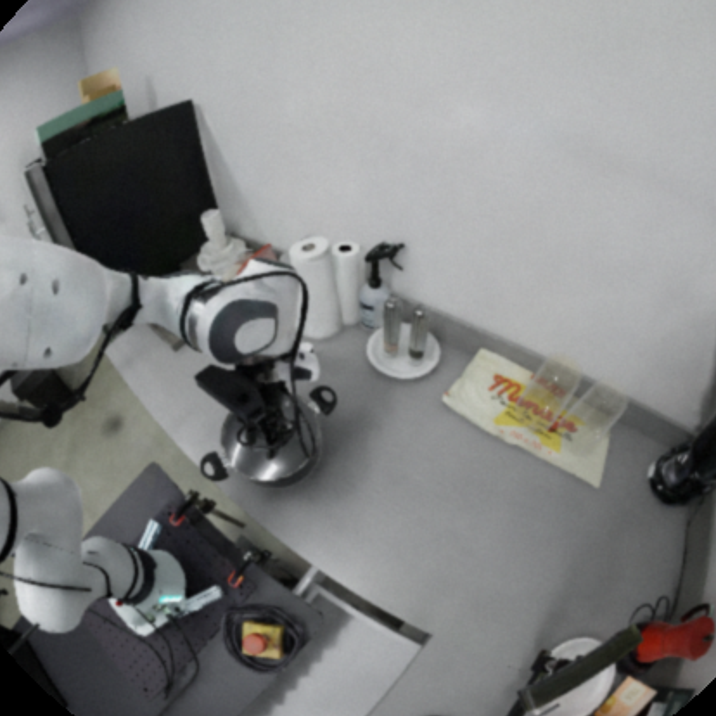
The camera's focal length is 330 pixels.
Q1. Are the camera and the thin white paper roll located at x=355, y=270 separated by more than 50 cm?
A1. yes

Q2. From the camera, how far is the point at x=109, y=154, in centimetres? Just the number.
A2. 79.6

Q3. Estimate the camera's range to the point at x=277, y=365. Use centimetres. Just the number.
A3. 48.5

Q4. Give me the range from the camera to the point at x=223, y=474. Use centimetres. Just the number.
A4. 69.5

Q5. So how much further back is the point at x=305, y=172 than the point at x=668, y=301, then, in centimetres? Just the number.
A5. 41.8

